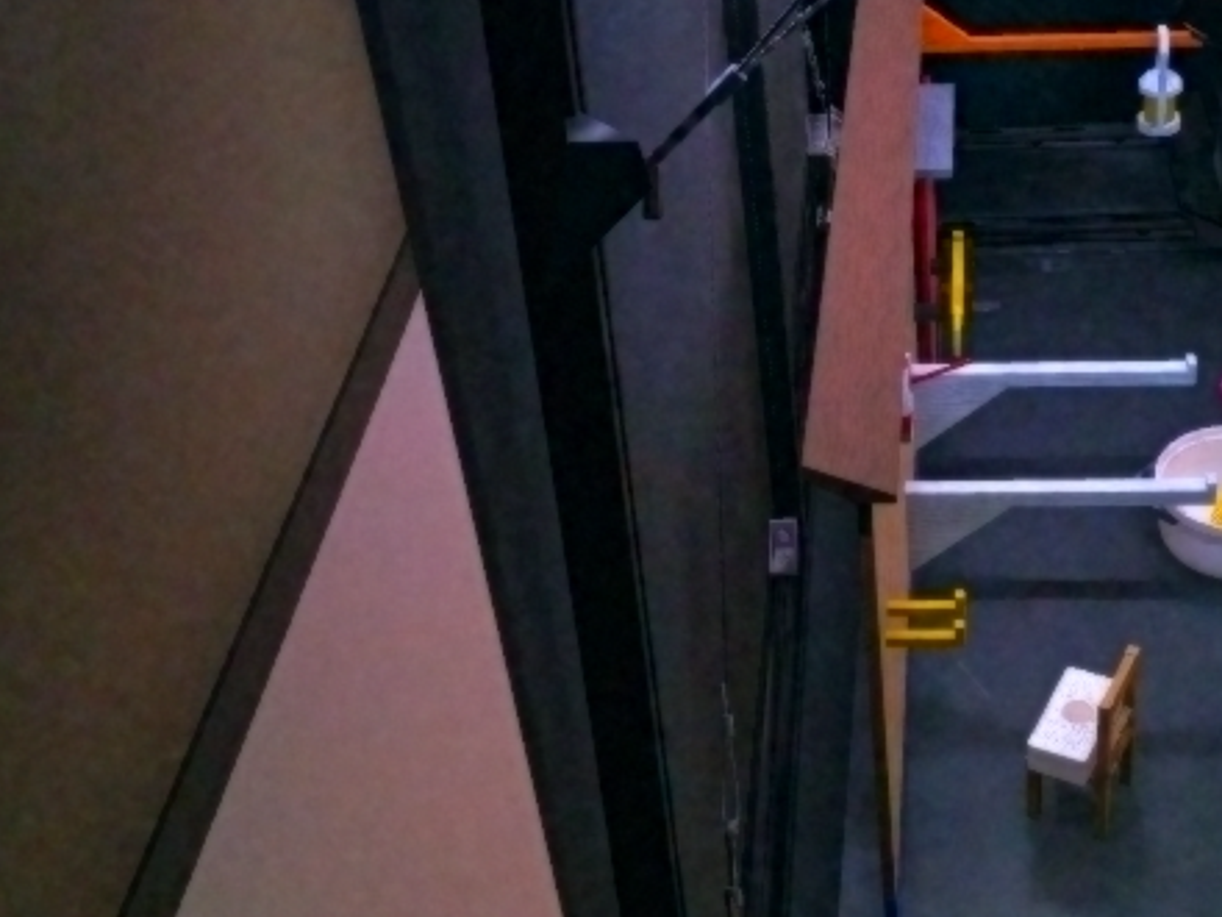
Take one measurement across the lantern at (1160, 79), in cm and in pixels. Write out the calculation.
Actual span ~ 8.1 cm
Edge pixels: (1160, 25), (1160, 136)
Span in the image = 136 - 25 = 111 px
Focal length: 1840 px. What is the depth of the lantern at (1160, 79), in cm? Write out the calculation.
Depth = focal length * actual span / span in the image = 1840 * 8.1 / 111 = 134.3 cm
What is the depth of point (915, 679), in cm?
122.0
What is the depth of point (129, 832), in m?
1.951
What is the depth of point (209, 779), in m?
2.141
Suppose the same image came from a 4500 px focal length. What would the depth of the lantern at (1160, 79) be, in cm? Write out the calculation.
Depth = focal length * actual span / span in the image = 4500 * 8.1 / 111 = 328.4 cm
